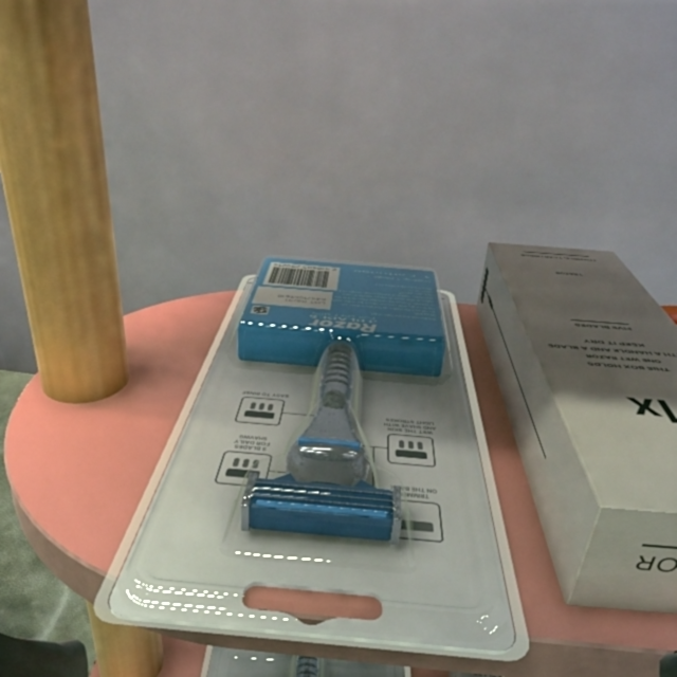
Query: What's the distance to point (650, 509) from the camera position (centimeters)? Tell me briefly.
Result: The distance between the lens and point (650, 509) is 14.8 centimeters.
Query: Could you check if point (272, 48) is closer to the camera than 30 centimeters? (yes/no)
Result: No.
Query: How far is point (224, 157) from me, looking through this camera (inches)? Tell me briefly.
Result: The range from the camera to point (224, 157) is 19.1 inches.
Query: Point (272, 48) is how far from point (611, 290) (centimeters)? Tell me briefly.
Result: The distance from point (611, 290) to point (272, 48) is 30.2 centimeters.
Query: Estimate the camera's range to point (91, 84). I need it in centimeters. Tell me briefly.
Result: Measured from the camera, point (91, 84) is 18.7 centimeters away.
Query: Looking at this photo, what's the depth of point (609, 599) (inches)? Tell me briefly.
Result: Point (609, 599) has a depth from the camera of 6.4 inches.
